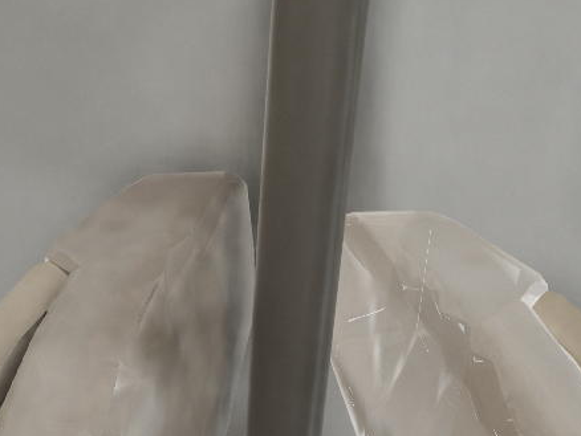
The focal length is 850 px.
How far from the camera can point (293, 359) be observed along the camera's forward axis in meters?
0.082

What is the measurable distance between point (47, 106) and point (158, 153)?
0.054 feet

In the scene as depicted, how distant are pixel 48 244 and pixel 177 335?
0.060m

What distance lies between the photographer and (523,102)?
0.095 meters

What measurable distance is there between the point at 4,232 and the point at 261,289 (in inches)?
2.31

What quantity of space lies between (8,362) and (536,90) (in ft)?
0.204

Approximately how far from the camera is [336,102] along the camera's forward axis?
0.071 metres

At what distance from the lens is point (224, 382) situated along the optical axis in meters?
0.086

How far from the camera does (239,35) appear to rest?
0.333ft

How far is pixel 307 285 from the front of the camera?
0.257 feet

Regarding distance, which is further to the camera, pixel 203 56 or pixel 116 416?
pixel 203 56

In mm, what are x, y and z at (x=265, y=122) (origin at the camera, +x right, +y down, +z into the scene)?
(-2, -8, 75)

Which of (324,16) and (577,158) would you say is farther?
(577,158)

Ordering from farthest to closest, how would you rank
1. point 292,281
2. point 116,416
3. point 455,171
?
1. point 455,171
2. point 292,281
3. point 116,416

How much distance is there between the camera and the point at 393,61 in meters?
0.098

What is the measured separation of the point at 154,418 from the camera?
0.208 feet

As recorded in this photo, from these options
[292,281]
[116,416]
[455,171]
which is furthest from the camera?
[455,171]

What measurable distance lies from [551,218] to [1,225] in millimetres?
76

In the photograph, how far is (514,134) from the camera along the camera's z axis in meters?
0.097

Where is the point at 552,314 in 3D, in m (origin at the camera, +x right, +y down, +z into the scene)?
(0.022, 0.008, 0.072)

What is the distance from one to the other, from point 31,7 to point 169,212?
46mm

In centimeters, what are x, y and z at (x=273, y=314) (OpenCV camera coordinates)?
(-0.2, 0.9, 8.0)

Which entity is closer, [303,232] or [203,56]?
[303,232]
